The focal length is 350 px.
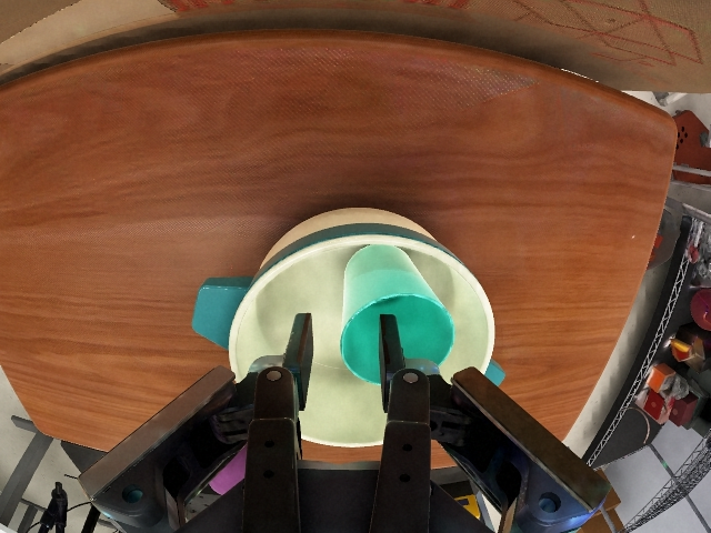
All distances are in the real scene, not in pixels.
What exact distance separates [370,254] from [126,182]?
5.65 inches

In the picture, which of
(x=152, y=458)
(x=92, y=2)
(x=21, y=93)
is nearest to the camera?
(x=152, y=458)

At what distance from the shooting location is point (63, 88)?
0.138 metres

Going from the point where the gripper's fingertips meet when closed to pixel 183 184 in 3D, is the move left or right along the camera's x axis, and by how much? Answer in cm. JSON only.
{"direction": "left", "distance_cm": 8.8}

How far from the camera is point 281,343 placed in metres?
0.214

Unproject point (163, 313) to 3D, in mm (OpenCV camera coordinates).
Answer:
(-123, 30, 203)

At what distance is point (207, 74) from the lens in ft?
0.490

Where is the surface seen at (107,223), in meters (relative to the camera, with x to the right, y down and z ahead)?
(-0.149, -0.026, 0.175)

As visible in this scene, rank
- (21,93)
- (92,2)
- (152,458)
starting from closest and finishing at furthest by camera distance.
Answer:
(152,458) → (92,2) → (21,93)

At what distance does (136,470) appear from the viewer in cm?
6.7

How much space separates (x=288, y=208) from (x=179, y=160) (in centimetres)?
6.6

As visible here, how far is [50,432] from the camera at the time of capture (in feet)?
0.835

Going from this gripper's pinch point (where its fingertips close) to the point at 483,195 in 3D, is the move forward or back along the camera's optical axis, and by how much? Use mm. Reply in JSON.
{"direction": "forward", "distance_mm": 37}

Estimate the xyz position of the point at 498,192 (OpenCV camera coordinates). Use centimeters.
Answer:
(8.2, -4.2, 18.8)

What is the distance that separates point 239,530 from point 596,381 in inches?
13.23

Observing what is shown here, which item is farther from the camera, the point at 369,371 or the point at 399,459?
the point at 369,371

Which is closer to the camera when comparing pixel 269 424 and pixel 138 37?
pixel 269 424

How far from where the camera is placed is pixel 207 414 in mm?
91

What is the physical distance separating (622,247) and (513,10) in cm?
18.2

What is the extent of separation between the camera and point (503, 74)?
160 millimetres

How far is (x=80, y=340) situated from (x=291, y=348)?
0.676ft

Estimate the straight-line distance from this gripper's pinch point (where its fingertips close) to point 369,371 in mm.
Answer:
22

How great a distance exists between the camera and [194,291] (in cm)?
19.9

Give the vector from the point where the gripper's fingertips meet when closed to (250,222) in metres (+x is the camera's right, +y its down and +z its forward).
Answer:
(-0.053, -0.052, 0.033)

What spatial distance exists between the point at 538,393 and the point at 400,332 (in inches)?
6.98

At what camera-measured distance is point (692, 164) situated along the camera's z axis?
0.938 metres
